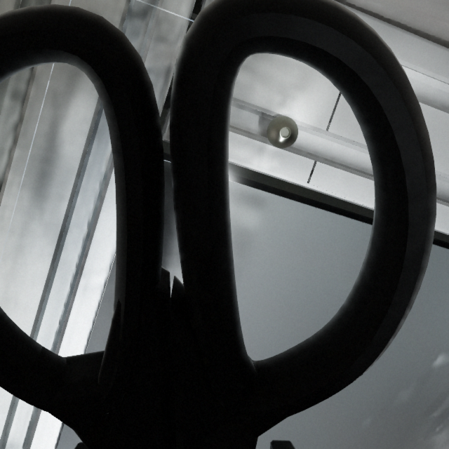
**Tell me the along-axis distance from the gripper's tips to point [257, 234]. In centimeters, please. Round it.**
9 cm

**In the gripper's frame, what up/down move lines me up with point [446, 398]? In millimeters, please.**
Down: 77 mm

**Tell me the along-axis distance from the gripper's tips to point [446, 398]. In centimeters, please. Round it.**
9 cm

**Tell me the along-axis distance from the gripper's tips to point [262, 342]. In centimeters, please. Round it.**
8 cm

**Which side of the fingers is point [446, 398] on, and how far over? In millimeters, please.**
Right: 98 mm

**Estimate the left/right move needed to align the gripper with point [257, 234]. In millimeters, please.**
Right: 22 mm

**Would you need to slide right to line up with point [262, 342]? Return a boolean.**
True

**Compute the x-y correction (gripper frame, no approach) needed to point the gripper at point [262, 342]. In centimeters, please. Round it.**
Right: 2 cm, down: 4 cm

